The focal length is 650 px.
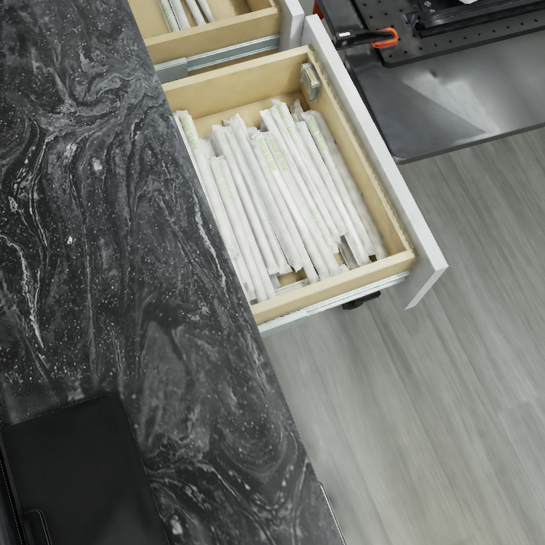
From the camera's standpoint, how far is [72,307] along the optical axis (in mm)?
689

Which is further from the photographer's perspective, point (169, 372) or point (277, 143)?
point (277, 143)

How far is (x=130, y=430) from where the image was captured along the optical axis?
0.644 metres

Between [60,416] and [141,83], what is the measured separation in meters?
0.403

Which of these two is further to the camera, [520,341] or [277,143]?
[520,341]

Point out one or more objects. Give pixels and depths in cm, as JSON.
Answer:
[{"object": "open wooden drawer", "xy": [314, 81], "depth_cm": 90.8}]

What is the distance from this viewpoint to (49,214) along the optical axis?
0.726 metres

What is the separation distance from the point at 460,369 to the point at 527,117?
2.562 feet

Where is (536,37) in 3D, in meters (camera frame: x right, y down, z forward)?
(0.418, -0.372, 1.020)

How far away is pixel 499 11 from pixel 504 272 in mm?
848

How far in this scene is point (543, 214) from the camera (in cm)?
175.8

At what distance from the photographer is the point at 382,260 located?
80.8cm

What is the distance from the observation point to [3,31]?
812 mm

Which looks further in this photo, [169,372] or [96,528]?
[169,372]

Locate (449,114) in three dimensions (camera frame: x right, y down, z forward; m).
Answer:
(0.261, -0.234, 0.956)

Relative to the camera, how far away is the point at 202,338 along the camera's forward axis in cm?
68.6

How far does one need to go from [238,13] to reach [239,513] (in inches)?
30.21

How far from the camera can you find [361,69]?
38.33 inches
